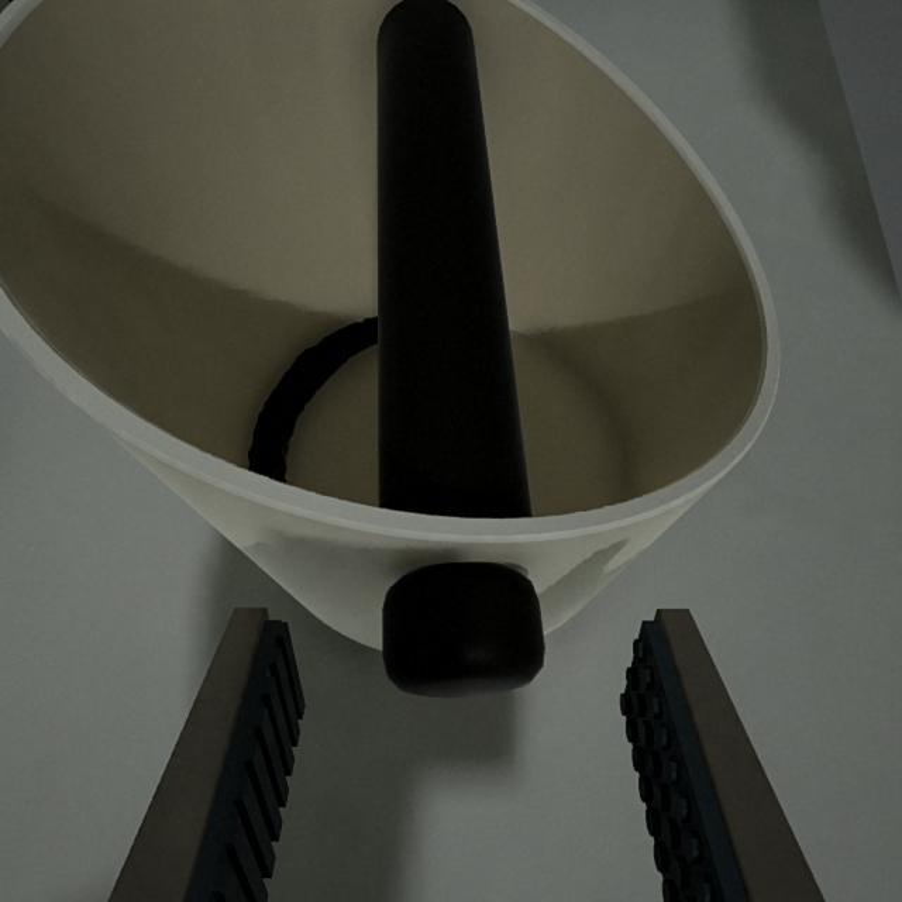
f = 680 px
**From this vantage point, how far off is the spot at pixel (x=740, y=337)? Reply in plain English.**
I'd estimate 15.5 centimeters.

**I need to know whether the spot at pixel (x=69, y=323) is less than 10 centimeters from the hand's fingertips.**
yep

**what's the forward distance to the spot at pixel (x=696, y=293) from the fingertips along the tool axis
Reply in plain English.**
Still 10.7 centimeters.

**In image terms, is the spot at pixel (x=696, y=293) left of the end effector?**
nope

